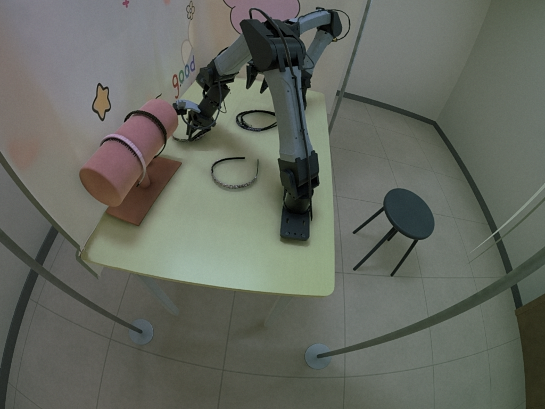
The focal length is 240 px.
What's the distance from my viewpoint to the light pink headband at column 132, row 145?
Approximately 444 mm

Based on this photo, what's the distance between the beaded headband at column 216, row 181 and the light pink headband at column 132, row 145?
Approximately 257 mm

From the camera's point of view, is the beaded headband at column 216, row 181 or the black headband at column 154, row 117 farther away?
The beaded headband

